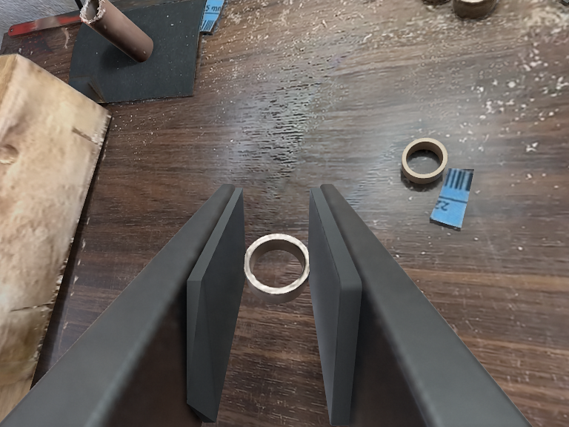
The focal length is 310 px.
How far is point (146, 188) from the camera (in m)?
0.224
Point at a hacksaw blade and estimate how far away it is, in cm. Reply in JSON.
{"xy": [54, 22], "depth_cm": 28.9}
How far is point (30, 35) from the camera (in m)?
0.305
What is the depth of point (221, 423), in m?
0.178
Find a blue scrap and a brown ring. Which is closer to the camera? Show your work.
Blue scrap: at (213, 11), depth ≈ 22.5 cm
Brown ring: at (290, 292), depth ≈ 9.0 cm
Comparison: 9.0 < 22.5
Answer: brown ring
